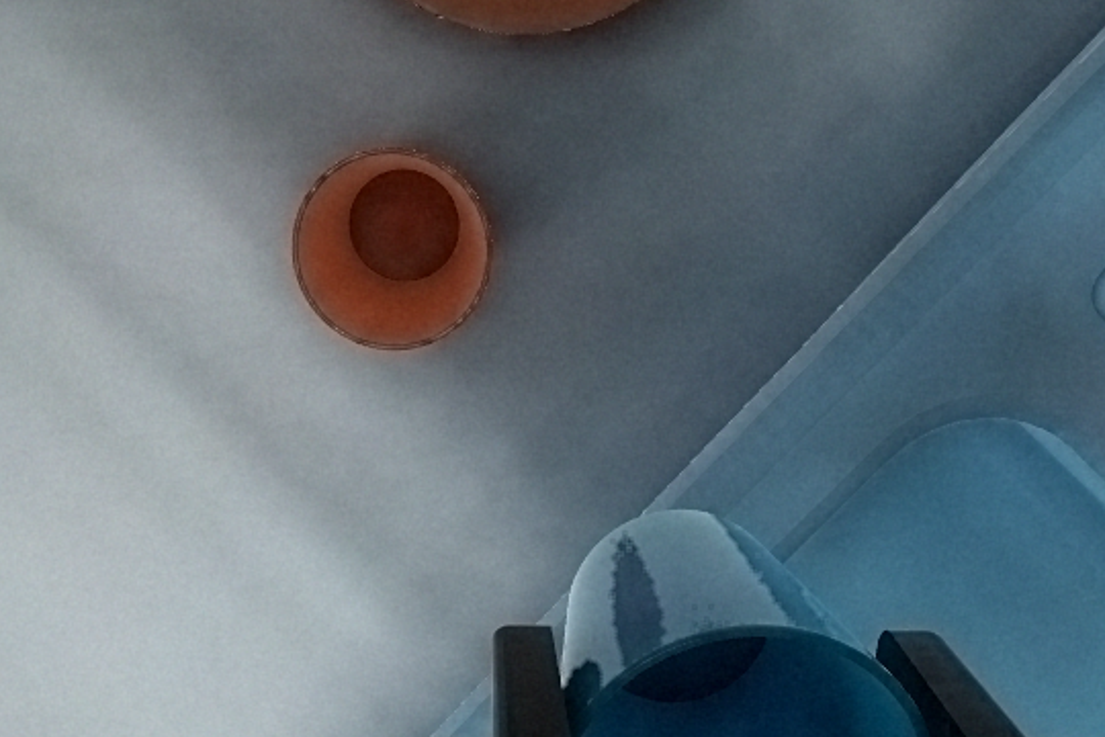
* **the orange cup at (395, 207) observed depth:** 13.1 inches
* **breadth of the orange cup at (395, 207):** 1.6 inches
